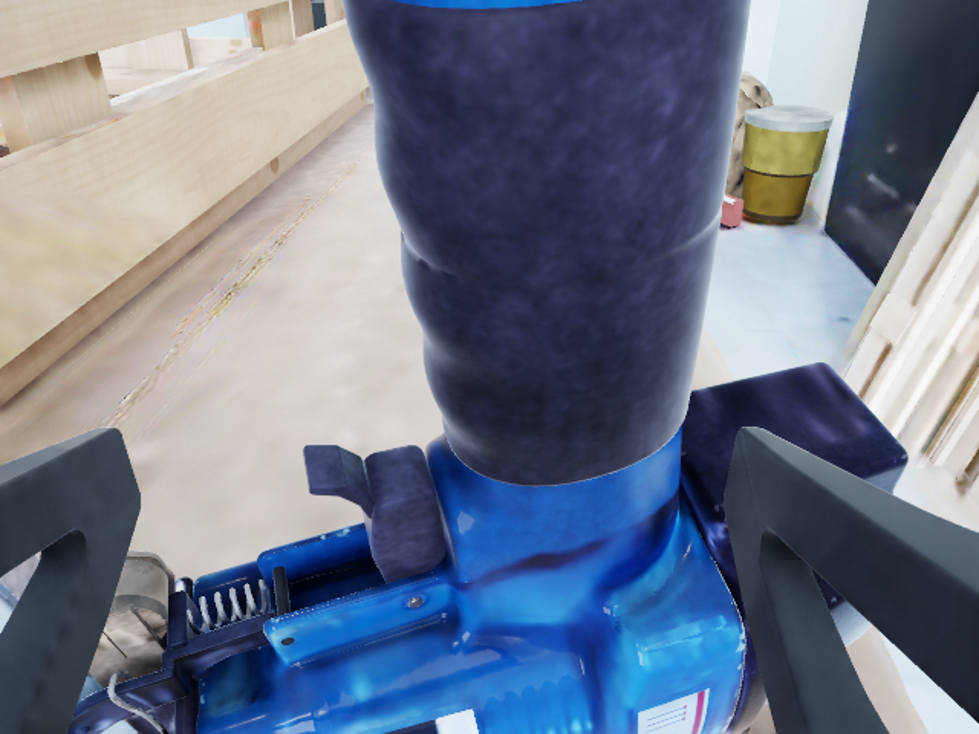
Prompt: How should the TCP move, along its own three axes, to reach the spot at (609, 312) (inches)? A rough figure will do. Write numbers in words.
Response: Right: one inch, up: one inch and forward: one inch

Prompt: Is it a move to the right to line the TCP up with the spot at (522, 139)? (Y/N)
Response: Y

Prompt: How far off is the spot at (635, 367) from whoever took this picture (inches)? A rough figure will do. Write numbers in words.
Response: Five inches

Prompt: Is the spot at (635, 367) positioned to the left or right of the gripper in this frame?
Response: Right

